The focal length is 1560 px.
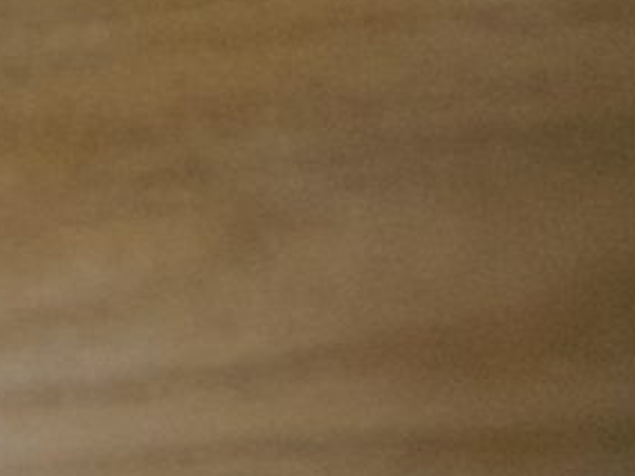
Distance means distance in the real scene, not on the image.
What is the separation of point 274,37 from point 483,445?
55 mm

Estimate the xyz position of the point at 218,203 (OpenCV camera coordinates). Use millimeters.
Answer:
(-12, -4, 189)

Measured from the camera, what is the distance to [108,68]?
0.623 ft

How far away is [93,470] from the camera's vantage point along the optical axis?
0.189m

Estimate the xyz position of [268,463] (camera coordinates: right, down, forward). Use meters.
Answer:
(-0.006, 0.027, 0.188)

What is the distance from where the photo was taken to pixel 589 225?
0.188 metres

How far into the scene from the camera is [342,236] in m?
0.189

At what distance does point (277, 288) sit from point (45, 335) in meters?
0.029

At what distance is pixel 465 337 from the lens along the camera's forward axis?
7.40 inches

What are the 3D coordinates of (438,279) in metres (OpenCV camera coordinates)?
(0.015, 0.005, 0.188)

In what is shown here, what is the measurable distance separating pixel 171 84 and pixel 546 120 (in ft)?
0.148

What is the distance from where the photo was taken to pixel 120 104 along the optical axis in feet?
0.622

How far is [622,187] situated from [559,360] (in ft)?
0.072

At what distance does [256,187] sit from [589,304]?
0.042 m

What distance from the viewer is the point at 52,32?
0.623ft

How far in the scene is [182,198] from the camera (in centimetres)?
18.9

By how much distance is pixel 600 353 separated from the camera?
0.616 ft

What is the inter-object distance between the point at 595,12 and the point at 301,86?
0.119 feet
